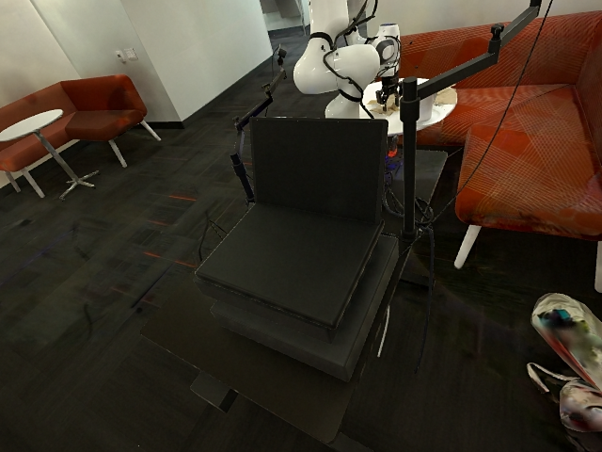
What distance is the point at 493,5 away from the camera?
6.585 ft

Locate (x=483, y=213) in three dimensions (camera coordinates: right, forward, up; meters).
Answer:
(0.771, 1.345, 0.054)

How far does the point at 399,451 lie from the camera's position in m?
1.17

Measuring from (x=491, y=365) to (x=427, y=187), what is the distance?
32.63 inches

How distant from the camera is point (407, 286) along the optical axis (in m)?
1.66

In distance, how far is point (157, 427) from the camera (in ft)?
4.67

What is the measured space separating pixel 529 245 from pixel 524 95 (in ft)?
2.92

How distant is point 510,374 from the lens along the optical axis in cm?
126.7

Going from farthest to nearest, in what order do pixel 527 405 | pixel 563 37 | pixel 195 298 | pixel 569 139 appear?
pixel 563 37, pixel 569 139, pixel 527 405, pixel 195 298

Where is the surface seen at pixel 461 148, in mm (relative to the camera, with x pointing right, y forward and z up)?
(1230, 2437, 595)

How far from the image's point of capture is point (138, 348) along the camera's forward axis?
1.76m

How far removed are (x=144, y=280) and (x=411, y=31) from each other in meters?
2.57

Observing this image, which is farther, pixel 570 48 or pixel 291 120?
pixel 570 48

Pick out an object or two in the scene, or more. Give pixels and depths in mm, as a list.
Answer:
- brown napkin (448, 95): 1491 mm

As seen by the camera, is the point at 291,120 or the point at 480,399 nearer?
the point at 291,120

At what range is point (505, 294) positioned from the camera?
4.962ft

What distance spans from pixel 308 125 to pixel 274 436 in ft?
4.03

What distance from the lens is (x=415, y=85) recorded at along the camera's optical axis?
62.1 cm
